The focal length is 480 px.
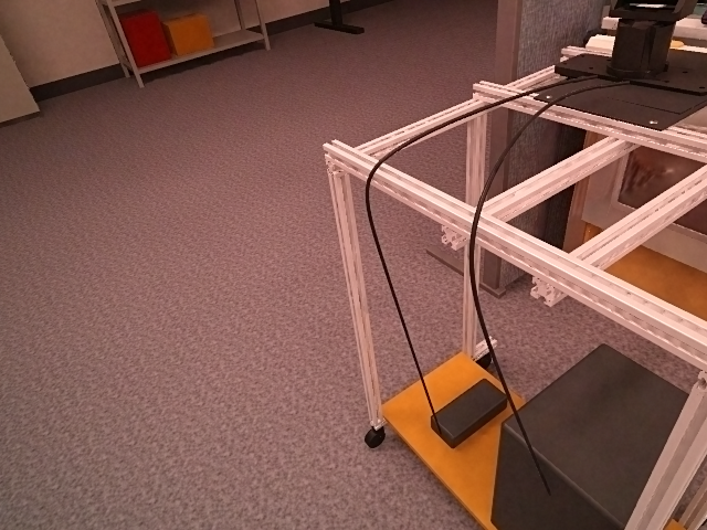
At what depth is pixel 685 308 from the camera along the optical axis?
1076 mm

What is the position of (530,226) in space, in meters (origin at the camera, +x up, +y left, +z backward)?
(0.096, -0.446, -1.229)

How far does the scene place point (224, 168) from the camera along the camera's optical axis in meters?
2.111

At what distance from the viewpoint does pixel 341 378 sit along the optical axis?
112.0 centimetres

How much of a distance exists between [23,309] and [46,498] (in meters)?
0.730

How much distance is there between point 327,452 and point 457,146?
1.423 metres

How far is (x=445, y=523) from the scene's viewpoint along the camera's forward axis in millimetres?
842

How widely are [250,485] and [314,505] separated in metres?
0.137

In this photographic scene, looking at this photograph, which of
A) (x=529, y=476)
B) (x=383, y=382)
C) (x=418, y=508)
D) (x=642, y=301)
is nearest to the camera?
(x=642, y=301)

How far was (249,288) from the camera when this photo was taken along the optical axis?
4.669 ft

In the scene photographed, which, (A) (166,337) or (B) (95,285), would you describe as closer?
(A) (166,337)

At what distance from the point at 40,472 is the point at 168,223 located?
975 mm

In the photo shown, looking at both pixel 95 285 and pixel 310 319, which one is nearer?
pixel 310 319

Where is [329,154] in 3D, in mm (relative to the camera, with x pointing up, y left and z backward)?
(138, 30, -602)

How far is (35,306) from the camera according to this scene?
1482 mm

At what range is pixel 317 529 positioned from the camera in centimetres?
85.9

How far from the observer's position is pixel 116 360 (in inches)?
49.32

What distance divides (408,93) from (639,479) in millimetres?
2343

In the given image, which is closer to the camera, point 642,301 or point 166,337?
point 642,301

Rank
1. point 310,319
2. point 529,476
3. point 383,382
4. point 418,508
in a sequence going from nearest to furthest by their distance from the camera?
point 529,476 → point 418,508 → point 383,382 → point 310,319

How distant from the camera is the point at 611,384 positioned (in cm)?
61.8

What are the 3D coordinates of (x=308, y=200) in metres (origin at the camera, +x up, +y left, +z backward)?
(0.240, 0.168, -1.796)

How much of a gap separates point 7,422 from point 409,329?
990 mm
